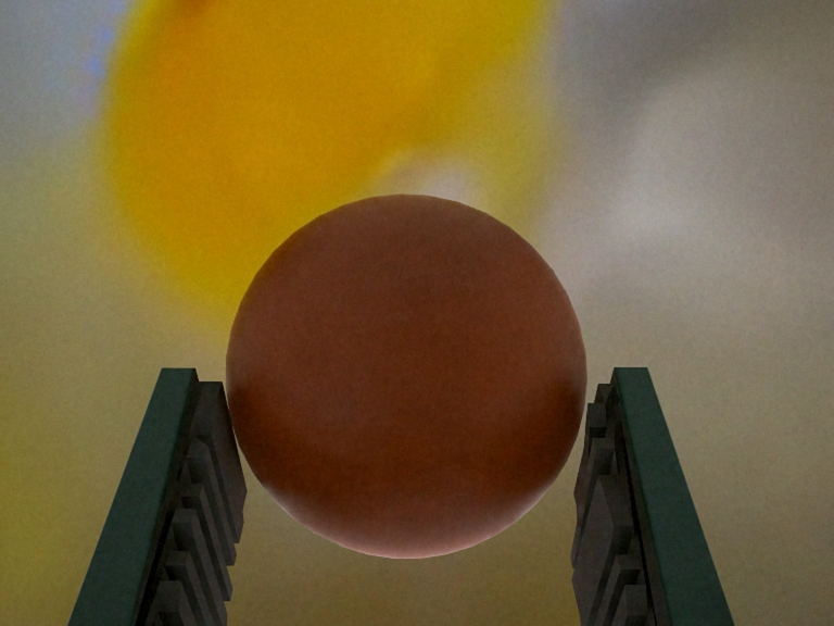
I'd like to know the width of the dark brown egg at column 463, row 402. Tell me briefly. Something like 44 millimeters.
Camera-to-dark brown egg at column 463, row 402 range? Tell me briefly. Depth: 95 millimeters.
